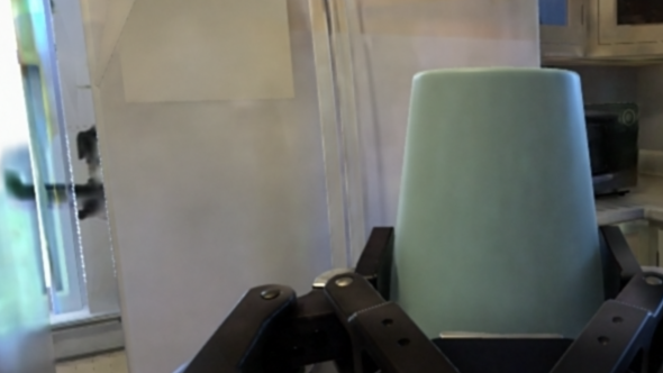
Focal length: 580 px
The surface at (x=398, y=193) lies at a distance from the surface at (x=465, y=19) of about 41 centimeters.
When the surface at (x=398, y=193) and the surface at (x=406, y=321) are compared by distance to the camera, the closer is the surface at (x=406, y=321).
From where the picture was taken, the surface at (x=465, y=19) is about 123 centimeters away.
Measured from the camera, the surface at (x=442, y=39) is 122 centimeters away.
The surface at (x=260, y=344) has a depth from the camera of 15 centimeters.
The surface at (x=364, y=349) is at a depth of 14 centimeters.
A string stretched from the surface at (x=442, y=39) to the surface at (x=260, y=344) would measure 115 centimeters.
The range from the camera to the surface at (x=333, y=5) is 114 centimeters.
